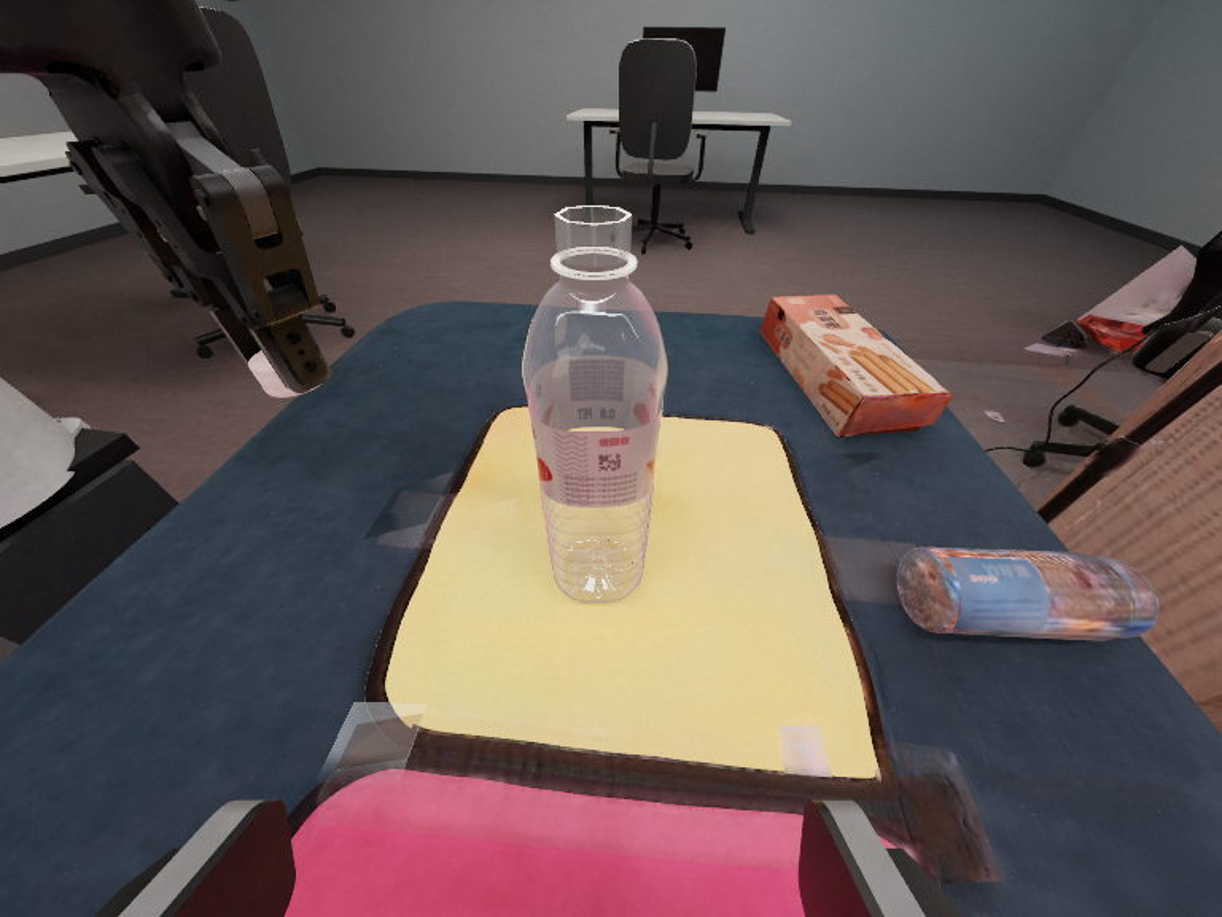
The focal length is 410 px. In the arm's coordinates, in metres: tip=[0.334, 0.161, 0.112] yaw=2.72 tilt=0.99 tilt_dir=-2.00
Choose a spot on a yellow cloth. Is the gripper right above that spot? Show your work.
Yellow cloth: at (743, 664)
Spot straight below the gripper: (581, 860)
Gap right in the image ≈ 0.094 m
Gap up in the image ≈ 0.085 m
Image right, in the arm's axes = (cos(yaw), sin(yaw)) = (cos(2.72), sin(2.72)) = (-0.912, 0.409)
Image up, in the arm's axes = (-sin(yaw), cos(yaw)) = (-0.409, -0.912)
Move = gap right · image right + gap up · image up = 0.094 · (-0.912, 0.409) + 0.085 · (-0.409, -0.912) = (-0.120, -0.039) m
Goal = tip + move = (0.334, 0.161) + (-0.120, -0.039) = (0.214, 0.122) m
Length of the move = √((-0.120)² + (-0.039)²) = 0.126 m
Lined up (within 0.02 m)? 0.126 ≥ 0.02, so no
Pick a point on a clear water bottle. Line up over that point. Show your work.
Clear water bottle: at (579, 363)
Spot straight below the gripper: (581, 860)
Gap right in the image ≈ 0.000 m
Gap up in the image ≈ 0.123 m
Image right, in the arm's axes = (cos(yaw), sin(yaw)) = (cos(2.72), sin(2.72)) = (-0.912, 0.409)
Image up, in the arm's axes = (-sin(yaw), cos(yaw)) = (-0.409, -0.912)
Move = gap right · image right + gap up · image up = 0.000 · (-0.912, 0.409) + 0.123 · (-0.409, -0.912) = (-0.050, -0.112) m
Goal = tip + move = (0.334, 0.161) + (-0.050, -0.112) = (0.284, 0.049) m
Length of the move = √((-0.050)² + (-0.112)²) = 0.123 m
Lined up to begin with (within 0.02 m)? 0.123 ≥ 0.02, so no
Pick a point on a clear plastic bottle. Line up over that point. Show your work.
Clear plastic bottle: at (1035, 608)
Spot straight below the gripper: (581, 860)
Gap right in the image ≈ 0.253 m
Gap up in the image ≈ 0.101 m
Image right, in the arm's axes = (cos(yaw), sin(yaw)) = (cos(2.72), sin(2.72)) = (-0.912, 0.409)
Image up, in the arm's axes = (-sin(yaw), cos(yaw)) = (-0.409, -0.912)
Move = gap right · image right + gap up · image up = 0.253 · (-0.912, 0.409) + 0.101 · (-0.409, -0.912) = (-0.272, 0.011) m
Goal = tip + move = (0.334, 0.161) + (-0.272, 0.011) = (0.062, 0.172) m
Length of the move = √((-0.272)² + 0.011²) = 0.272 m
Lined up to begin with (within 0.02 m)? 0.272 ≥ 0.02, so no
